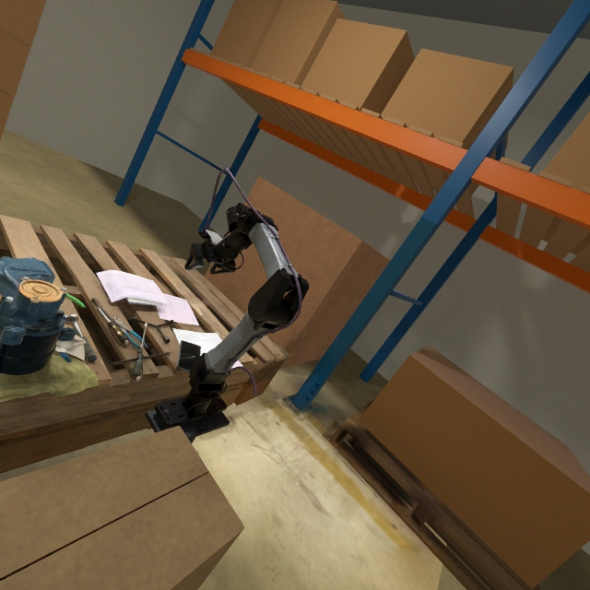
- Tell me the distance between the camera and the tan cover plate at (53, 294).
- ~67.8 cm
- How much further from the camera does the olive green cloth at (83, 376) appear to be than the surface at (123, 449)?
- ~21.9 cm
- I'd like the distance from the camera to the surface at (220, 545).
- ~50.5 cm
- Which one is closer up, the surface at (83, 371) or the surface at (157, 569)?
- the surface at (157, 569)
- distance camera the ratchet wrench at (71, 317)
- ~90.0 cm
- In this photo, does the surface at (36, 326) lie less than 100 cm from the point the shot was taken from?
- yes
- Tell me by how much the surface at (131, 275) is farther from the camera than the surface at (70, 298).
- ~27.7 cm
